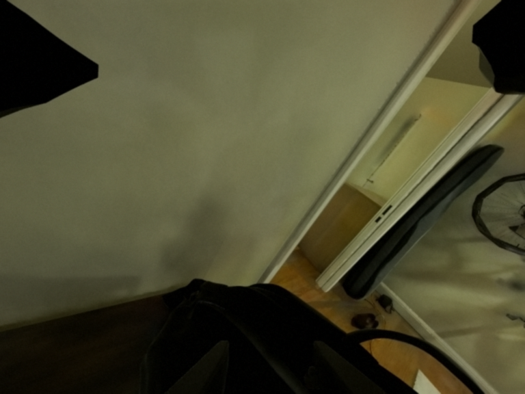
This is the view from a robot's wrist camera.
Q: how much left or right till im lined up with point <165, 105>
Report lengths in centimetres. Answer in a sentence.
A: Compared with the fingertips, point <165, 105> sits off to the side by 13 cm to the left.
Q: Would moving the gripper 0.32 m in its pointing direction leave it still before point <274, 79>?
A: No.
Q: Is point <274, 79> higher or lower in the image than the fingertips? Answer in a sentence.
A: In the image, point <274, 79> appears higher than the fingertips.
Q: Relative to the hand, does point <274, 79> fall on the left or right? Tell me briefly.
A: Measured against the claw, point <274, 79> lies right.
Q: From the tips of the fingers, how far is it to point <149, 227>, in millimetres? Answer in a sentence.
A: From the end effector fingertips to point <149, 227> it is 343 mm.
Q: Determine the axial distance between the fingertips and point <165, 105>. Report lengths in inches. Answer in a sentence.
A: Projected onto the approach axis, the distance from the fingertips to point <165, 105> comes to 6 in.
